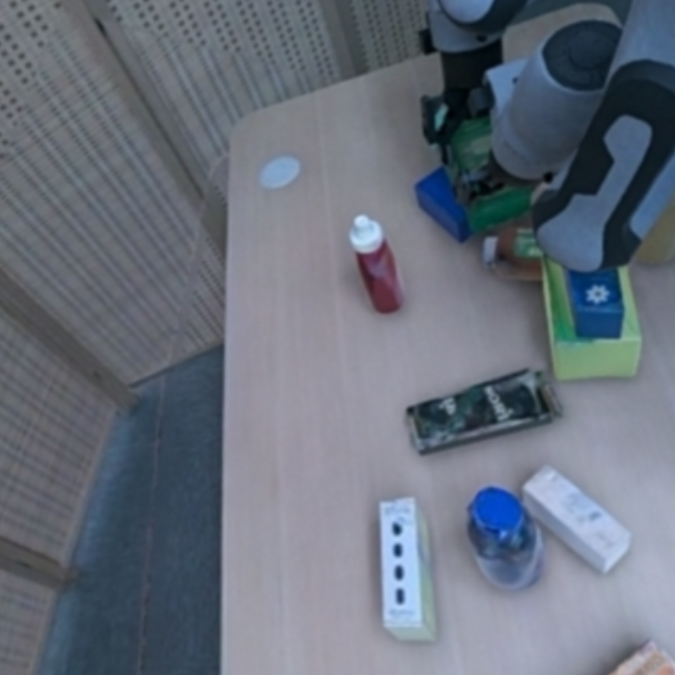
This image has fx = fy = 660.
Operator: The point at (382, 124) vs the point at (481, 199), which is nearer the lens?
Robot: the point at (481, 199)
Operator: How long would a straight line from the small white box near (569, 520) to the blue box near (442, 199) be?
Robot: about 18.9 in
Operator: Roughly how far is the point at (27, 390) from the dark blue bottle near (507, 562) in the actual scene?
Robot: about 50.0 in
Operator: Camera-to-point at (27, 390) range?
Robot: about 59.8 in
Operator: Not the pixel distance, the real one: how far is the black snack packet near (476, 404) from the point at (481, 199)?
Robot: about 10.9 in
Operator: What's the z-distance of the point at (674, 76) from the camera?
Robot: about 17.3 in
